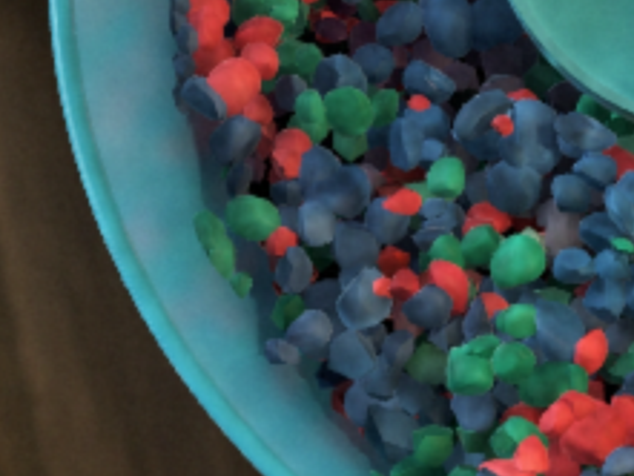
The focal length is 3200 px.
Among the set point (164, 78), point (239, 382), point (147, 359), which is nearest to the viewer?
point (239, 382)

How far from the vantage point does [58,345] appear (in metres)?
0.433

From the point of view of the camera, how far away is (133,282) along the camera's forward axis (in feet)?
1.204

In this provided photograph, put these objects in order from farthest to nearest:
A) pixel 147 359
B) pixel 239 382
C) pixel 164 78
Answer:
pixel 147 359
pixel 164 78
pixel 239 382

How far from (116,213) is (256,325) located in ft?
0.109

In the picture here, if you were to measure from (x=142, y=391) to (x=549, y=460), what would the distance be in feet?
0.235

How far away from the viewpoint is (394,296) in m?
0.388

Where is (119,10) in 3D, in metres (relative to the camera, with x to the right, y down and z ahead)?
(-0.024, -0.028, 0.390)

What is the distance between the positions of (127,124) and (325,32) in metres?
0.037

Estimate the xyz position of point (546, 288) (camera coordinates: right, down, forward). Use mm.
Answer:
(28, 6, 394)

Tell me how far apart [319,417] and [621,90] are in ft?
0.200

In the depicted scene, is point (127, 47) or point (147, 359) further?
point (147, 359)

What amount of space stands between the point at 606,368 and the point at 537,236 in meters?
0.019

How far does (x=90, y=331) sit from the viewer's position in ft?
1.424

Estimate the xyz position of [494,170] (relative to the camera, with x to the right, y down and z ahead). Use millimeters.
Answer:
(22, -8, 396)

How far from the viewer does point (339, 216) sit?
0.397 metres

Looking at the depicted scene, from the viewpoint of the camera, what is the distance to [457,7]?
0.407m

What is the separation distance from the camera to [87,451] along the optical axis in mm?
430

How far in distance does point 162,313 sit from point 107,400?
0.222 feet

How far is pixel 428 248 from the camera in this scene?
0.391 m

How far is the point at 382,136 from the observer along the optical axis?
1.321ft
